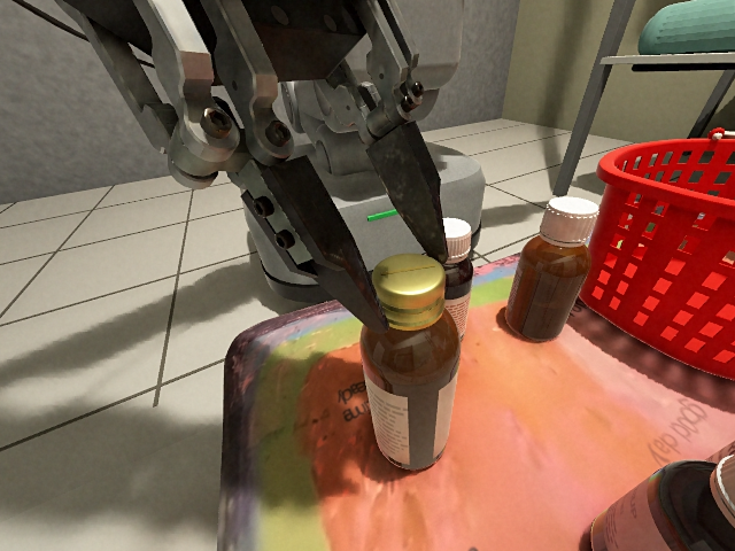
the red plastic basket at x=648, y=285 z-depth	0.193 m.
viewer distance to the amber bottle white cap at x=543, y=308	0.209 m.
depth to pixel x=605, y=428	0.170 m.
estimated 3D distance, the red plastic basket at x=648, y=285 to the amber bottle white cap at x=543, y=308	0.077 m.
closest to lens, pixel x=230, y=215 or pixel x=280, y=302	Pixel x=280, y=302.
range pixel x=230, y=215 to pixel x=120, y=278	0.428 m.
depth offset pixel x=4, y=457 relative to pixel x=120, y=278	-0.389 m.
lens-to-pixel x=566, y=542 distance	0.133 m.
